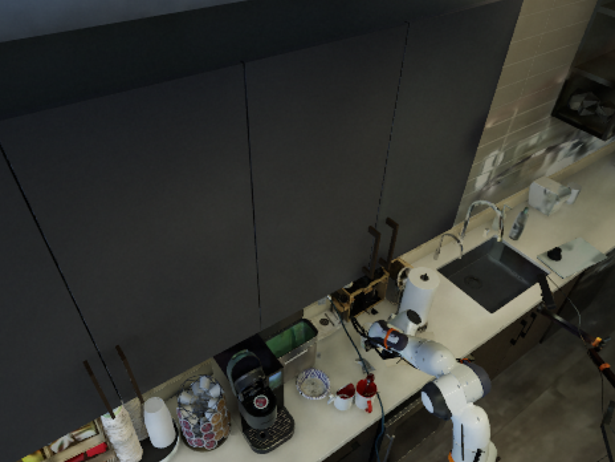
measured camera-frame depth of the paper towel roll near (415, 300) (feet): 7
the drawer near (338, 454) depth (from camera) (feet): 6
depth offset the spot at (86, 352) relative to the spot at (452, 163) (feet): -2
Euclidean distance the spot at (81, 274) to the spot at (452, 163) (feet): 4
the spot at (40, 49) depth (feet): 3
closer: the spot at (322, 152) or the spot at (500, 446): spot at (322, 152)
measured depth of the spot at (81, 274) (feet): 3
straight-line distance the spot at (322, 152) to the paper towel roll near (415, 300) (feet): 4
